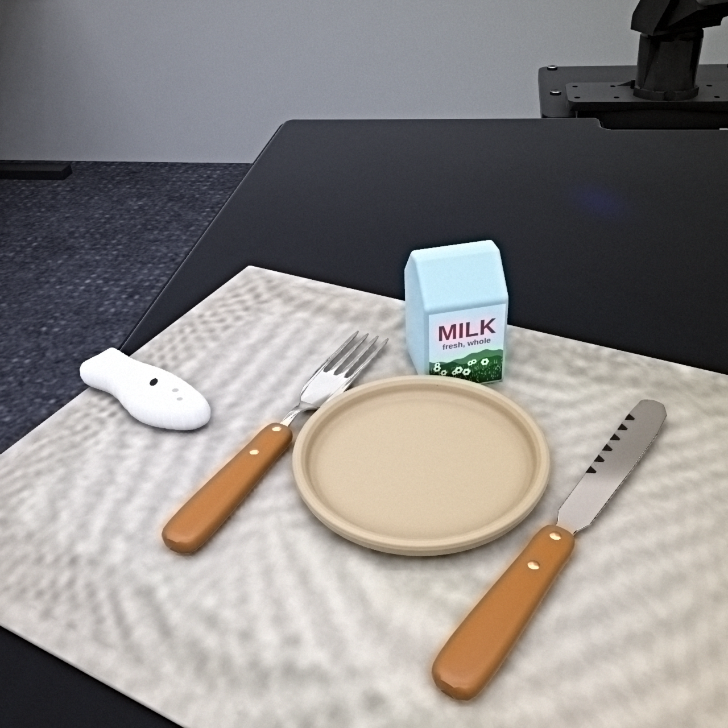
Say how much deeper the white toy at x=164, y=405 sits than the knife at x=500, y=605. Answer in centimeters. 11.2 centimetres
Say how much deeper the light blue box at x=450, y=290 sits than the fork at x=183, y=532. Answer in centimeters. 6.3 centimetres
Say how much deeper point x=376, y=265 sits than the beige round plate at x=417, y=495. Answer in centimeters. 20.8 centimetres
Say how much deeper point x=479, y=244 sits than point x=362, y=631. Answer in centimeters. 10.8 centimetres
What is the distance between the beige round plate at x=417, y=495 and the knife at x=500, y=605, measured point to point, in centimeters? 7.4 centimetres
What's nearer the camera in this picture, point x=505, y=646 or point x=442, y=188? point x=505, y=646
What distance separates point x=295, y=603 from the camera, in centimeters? 33.2 centimetres
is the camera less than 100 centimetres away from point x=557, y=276 yes
